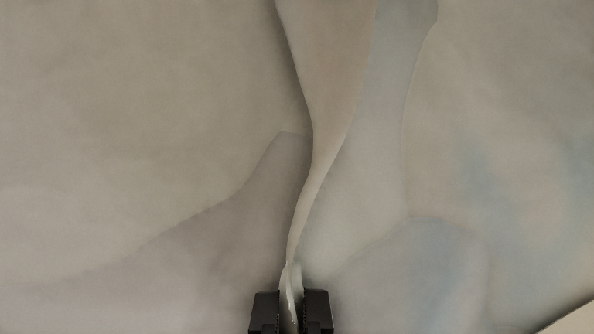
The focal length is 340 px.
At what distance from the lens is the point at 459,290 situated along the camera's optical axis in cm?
13.0

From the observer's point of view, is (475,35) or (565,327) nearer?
(565,327)

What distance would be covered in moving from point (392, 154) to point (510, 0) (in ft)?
0.28

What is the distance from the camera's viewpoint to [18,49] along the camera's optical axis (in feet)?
0.48

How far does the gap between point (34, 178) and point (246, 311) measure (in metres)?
0.10

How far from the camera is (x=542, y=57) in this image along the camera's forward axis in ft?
0.47

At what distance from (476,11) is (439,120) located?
0.173 feet

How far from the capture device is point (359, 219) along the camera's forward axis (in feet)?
0.45

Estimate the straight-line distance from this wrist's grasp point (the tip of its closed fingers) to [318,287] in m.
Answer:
0.01

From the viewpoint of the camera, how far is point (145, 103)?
145 millimetres

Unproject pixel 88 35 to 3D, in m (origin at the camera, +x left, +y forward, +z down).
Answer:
(0.091, 0.148, -0.057)

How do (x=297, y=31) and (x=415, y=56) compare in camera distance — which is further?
(x=415, y=56)

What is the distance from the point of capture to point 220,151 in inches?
5.80

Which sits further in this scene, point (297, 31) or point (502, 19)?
point (502, 19)

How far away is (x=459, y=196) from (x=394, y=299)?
0.05 meters

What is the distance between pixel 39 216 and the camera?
0.14 meters

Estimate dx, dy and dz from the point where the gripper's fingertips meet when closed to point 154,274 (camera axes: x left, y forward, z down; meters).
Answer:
(0.057, 0.011, -0.005)

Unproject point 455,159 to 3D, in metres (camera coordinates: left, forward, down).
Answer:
(-0.066, 0.142, -0.003)

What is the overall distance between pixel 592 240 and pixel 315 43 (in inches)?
5.33

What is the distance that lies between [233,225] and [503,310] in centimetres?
11.4

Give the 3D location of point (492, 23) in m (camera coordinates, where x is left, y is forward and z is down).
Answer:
(-0.086, 0.148, -0.063)

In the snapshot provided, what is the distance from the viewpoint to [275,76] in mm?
154

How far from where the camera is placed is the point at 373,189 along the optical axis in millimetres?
140

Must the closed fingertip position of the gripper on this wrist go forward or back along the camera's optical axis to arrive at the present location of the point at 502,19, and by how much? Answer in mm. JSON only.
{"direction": "forward", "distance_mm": 20}

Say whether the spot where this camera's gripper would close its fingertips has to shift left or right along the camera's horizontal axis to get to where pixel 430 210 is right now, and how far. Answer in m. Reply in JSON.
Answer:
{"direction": "right", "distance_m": 0.057}
